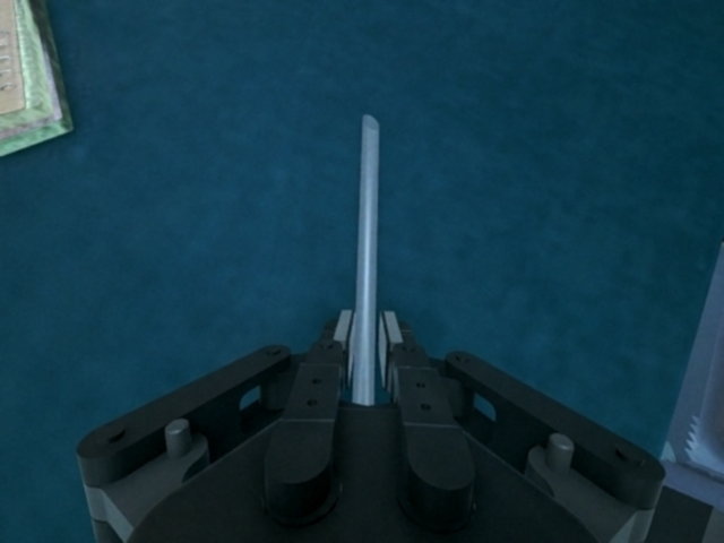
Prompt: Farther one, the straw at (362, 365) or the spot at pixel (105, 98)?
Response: the spot at pixel (105, 98)

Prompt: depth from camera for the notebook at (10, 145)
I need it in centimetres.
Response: 19.2 cm

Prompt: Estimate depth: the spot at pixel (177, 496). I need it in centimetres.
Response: 5.8 cm

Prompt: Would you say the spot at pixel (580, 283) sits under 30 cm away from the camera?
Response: yes

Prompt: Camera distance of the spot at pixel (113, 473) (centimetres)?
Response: 6.6 cm

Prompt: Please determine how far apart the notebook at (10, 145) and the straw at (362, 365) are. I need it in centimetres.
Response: 25.6 cm

